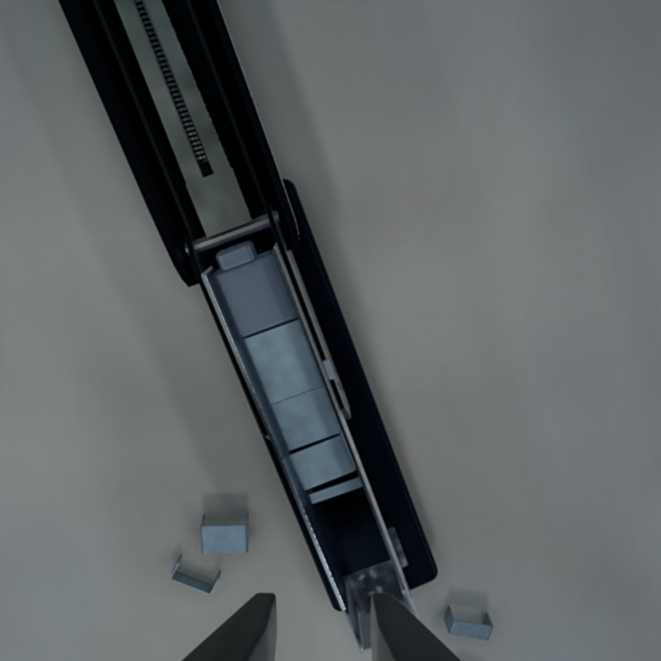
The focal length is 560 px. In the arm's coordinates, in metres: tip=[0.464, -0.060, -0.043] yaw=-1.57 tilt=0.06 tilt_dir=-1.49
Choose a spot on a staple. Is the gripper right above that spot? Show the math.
Staple: at (203, 585)
Where the gripper would land: (317, 507)
Offset right in the picture ~ -0.033 m
Offset up in the picture ~ -0.029 m
Picture right, in the arm's axes = (cos(yaw), sin(yaw)) = (cos(-1.57), sin(-1.57)) = (0.001, -1.000)
Picture up, in the arm's axes = (-sin(yaw), cos(yaw)) = (1.000, 0.001)
Move = offset right * picture right + offset up * picture up = -0.033 * (0.001, -1.000) + (-0.029) * (1.000, 0.001) = (-0.029, 0.033) m
Goal = tip + move = (0.464, -0.060) + (-0.029, 0.033) = (0.435, -0.027) m
Length of the move = sqrt((-0.029)**2 + 0.033**2) = 0.044 m
Lined up (within 0.02 m)? 0.044 >= 0.02, so no
